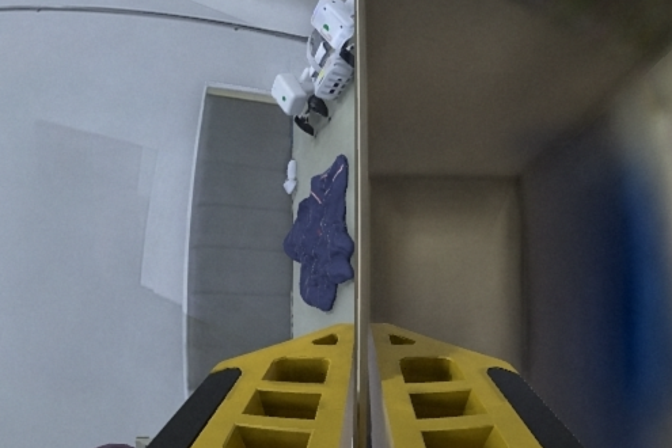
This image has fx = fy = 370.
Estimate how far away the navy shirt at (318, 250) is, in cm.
106.3
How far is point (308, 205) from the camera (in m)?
1.095
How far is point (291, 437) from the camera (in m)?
0.047
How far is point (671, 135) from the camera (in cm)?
12.3
